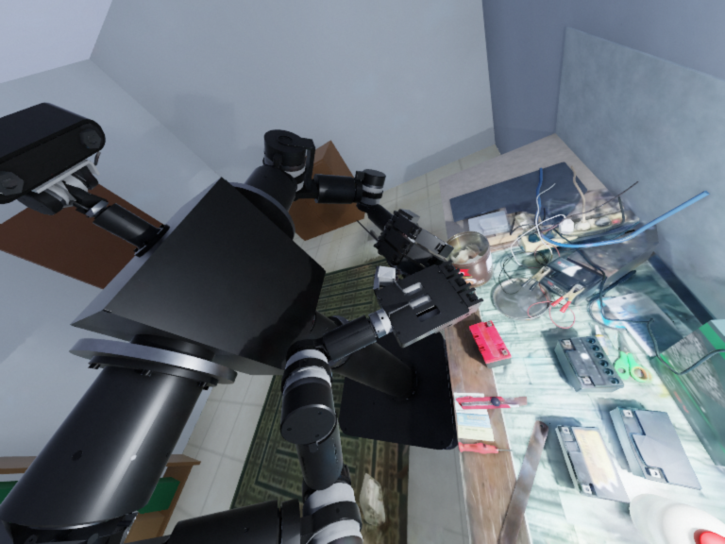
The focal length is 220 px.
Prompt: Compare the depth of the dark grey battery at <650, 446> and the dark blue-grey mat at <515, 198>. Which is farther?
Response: the dark blue-grey mat

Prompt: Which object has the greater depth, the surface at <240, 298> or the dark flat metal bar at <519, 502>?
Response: the dark flat metal bar at <519, 502>

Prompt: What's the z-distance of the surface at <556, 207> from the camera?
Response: 32 inches

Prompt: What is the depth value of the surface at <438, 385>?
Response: 40 inches

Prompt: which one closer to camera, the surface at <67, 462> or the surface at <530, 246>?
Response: the surface at <67, 462>

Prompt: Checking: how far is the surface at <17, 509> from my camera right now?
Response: 9 inches

